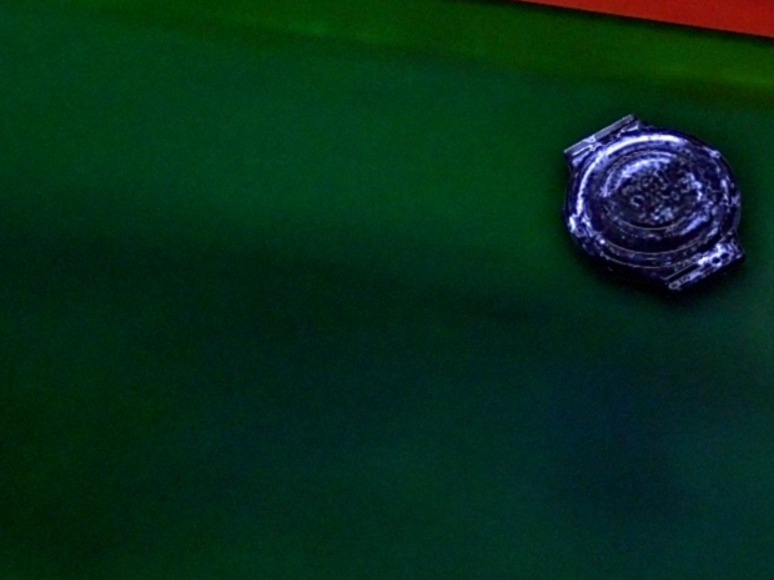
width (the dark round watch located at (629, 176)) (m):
0.05
